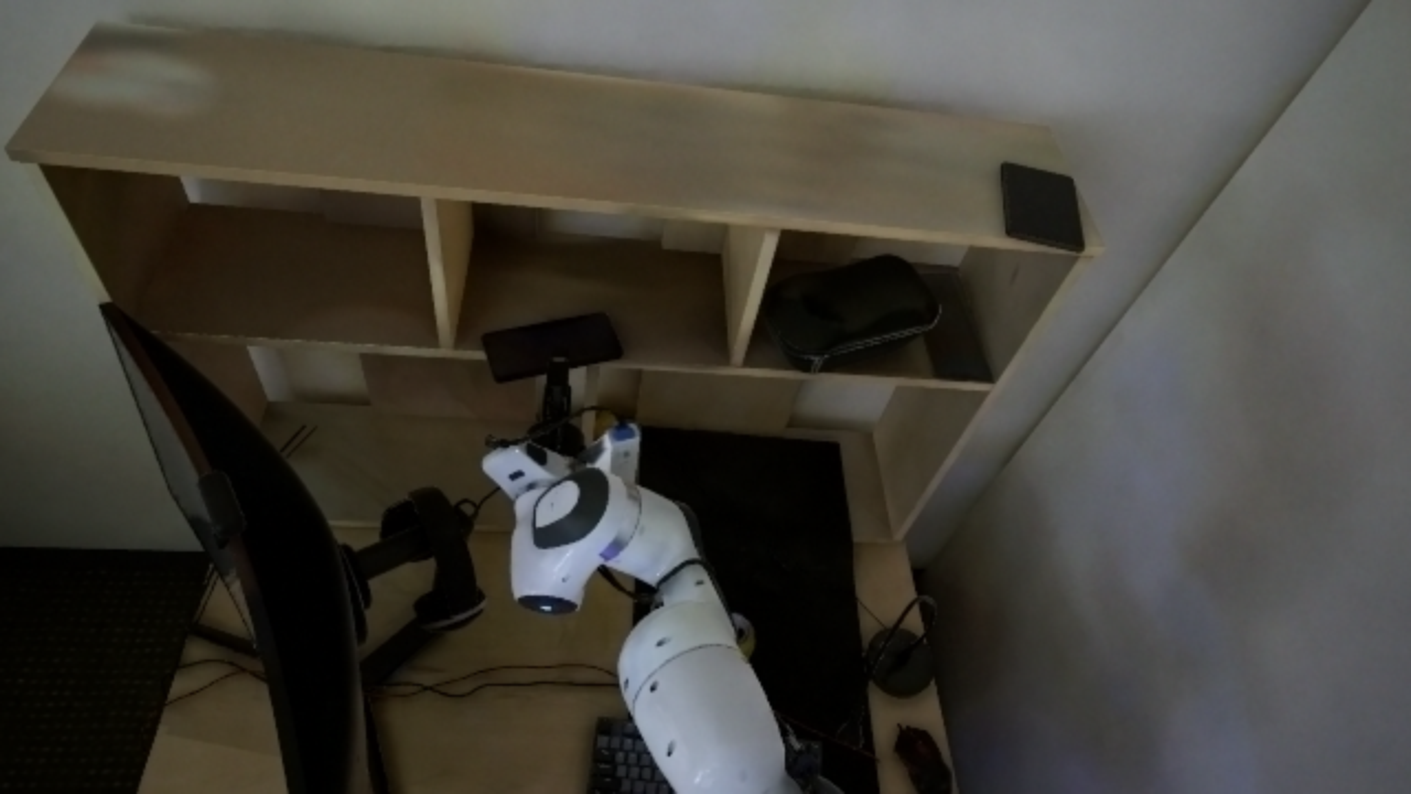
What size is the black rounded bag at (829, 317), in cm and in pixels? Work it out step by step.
Physical size ≈ 24.2 cm
Endpoints: (769, 334), (932, 289)
Size in pixels = √((932 - 769)² + (334 - 289)²) = 169 px
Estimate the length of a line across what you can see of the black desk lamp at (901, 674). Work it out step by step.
Physical size ≈ 11.7 cm
Endpoints: (864, 662), (930, 684)
Size in pixels = √((930 - 864)² + (684 - 662)²) = 70 px
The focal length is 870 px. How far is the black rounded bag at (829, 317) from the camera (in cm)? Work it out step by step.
Distance from the camera = focal length × physical size / size in pixels = 870 × 24.2 / 169 = 124.6 cm
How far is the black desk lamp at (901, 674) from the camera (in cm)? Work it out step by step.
Distance from the camera = focal length × physical size / size in pixels = 870 × 11.7 / 70 = 145.4 cm
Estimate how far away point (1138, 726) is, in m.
1.45
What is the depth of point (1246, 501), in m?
1.24
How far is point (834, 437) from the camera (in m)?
1.78
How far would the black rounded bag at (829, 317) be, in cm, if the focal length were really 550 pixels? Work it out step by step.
Distance from the camera = focal length × physical size / size in pixels = 550 × 24.2 / 169 = 78.8 cm
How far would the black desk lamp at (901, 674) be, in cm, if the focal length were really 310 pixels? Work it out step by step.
Distance from the camera = focal length × physical size / size in pixels = 310 × 11.7 / 70 = 51.8 cm
